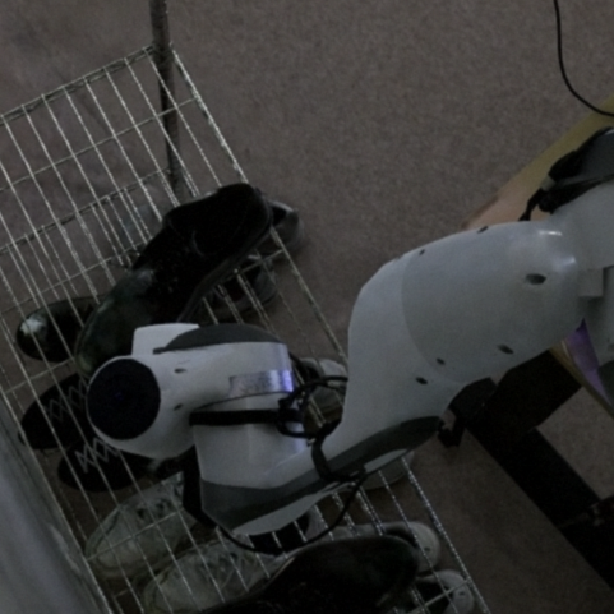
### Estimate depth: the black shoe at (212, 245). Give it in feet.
Roughly 5.8 feet

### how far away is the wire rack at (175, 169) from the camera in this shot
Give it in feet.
Roughly 7.4 feet

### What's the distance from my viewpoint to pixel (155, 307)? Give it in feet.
Roughly 5.5 feet

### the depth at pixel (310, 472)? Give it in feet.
Roughly 3.7 feet

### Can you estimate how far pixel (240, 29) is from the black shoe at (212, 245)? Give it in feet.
Roughly 2.9 feet

